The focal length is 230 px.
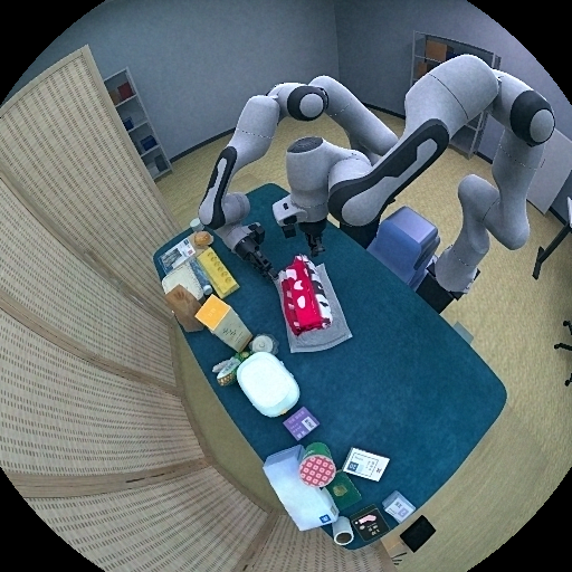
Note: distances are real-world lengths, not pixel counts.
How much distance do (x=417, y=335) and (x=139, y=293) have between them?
4.629 ft

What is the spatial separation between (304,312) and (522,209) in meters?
0.640

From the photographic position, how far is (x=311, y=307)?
0.610 metres

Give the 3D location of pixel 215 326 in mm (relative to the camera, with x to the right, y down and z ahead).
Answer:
(-163, 94, 514)

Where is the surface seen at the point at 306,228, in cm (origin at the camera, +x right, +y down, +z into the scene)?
(4.8, -13.5, 53.3)

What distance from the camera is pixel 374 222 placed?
1020mm

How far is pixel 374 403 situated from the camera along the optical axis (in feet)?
1.828

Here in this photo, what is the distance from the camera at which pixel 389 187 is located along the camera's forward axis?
0.322 metres

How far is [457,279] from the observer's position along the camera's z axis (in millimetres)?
641

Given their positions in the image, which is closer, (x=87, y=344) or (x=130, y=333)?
(x=87, y=344)

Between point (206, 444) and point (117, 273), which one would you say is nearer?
point (117, 273)

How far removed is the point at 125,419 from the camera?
0.671m

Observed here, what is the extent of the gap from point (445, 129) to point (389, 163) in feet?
0.372

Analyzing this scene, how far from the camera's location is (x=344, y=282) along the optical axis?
76.8 cm

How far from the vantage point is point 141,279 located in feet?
3.817

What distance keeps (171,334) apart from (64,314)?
943 millimetres

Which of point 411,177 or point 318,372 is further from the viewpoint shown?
point 318,372
